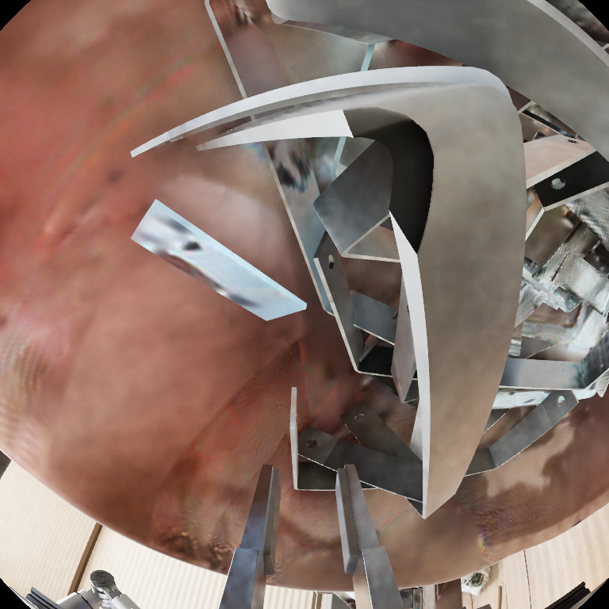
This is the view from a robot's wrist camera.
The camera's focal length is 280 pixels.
the spot at [312, 520] alignment move from the gripper's centerline:
Right 0.4 centimeters, then down 6.9 centimeters
the metal strip at [539, 422] from gripper fingertips:
14.0 centimeters
gripper advance to level with the spot at [312, 520]:
2.5 centimeters
gripper lateral delta to the spot at [578, 407]:
Right 20.1 centimeters
end effector lateral offset to the spot at [258, 467]:
Left 2.7 centimeters
the spot at [578, 407] depth along approach from the gripper tips:
2.6 centimeters
